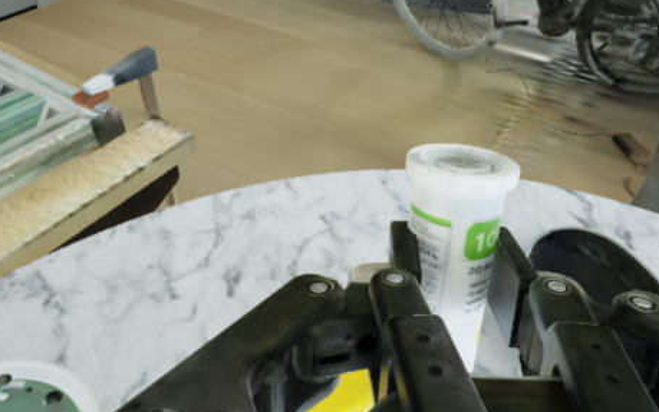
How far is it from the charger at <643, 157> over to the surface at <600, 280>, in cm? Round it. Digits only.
166
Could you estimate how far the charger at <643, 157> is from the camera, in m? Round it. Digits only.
1.77
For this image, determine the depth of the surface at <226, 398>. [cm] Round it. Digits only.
9
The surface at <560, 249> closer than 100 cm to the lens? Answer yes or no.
yes
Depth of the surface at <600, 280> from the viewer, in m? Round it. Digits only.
0.42
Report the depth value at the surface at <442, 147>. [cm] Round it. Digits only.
16
